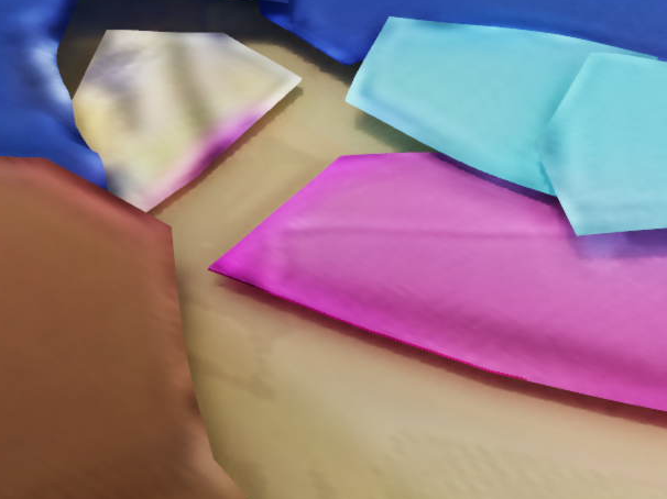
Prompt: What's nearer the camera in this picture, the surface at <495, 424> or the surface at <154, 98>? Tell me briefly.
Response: The surface at <495, 424> is nearer the lens.

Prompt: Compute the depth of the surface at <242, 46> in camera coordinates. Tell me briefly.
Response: Maybe 35cm.

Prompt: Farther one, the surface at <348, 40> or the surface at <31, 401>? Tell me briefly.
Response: The surface at <348, 40>, it's more distant.

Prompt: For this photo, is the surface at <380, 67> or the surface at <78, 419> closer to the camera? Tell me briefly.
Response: It's the surface at <78, 419>.

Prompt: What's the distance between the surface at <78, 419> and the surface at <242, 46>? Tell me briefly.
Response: About 9cm apart.

